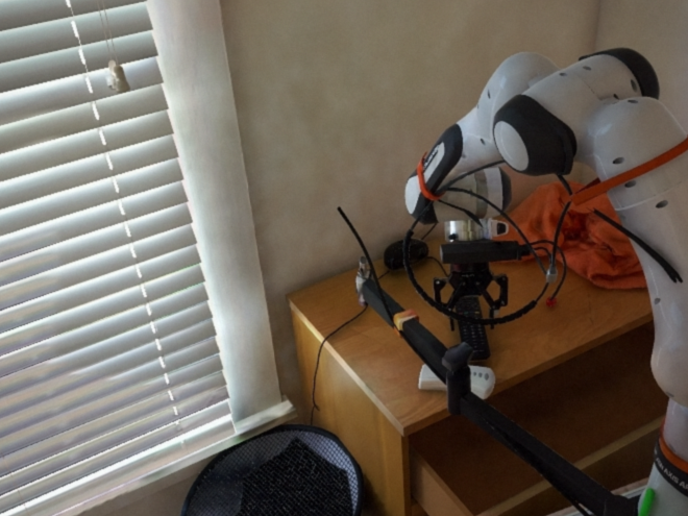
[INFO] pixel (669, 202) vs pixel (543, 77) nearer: Pixel (669, 202)
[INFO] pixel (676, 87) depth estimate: 1.69 meters
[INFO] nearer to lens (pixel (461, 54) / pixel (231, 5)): Pixel (231, 5)
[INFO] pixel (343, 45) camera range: 1.52 meters
